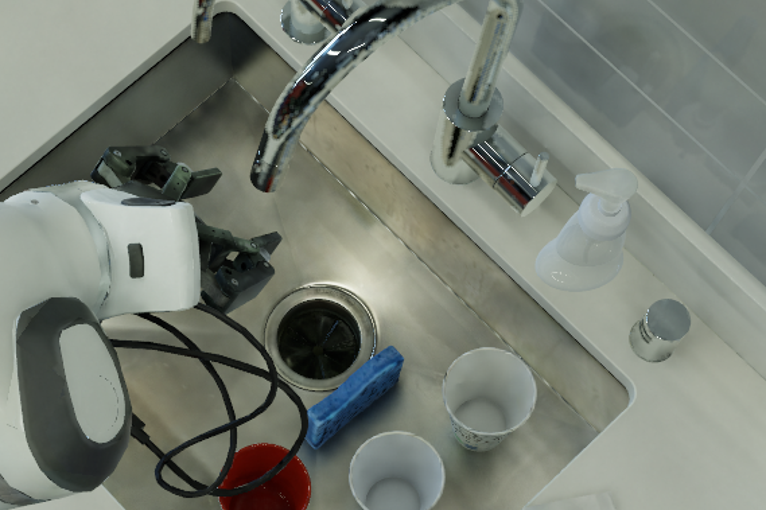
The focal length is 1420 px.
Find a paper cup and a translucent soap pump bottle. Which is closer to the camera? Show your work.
Paper cup: pixel (473, 397), depth ≈ 145.4 cm
Translucent soap pump bottle: pixel (588, 269), depth ≈ 127.3 cm
Comparison: 127.3 < 145.4
Closer: translucent soap pump bottle
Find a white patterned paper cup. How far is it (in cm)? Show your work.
Position in the image: (400, 474)
Endpoints: (359, 504), (434, 448)
Apparent size = sqrt((434 - 359)^2 + (504 - 448)^2) = 94 px
True size ≈ 8.9 cm
Depth = focal length * true size / apparent size = 1420 * 8.9 / 94 = 134.4 cm
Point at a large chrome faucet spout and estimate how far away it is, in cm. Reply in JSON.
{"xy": [307, 96], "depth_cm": 99.2}
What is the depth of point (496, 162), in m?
1.262
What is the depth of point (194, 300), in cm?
86.1
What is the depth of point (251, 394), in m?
1.470
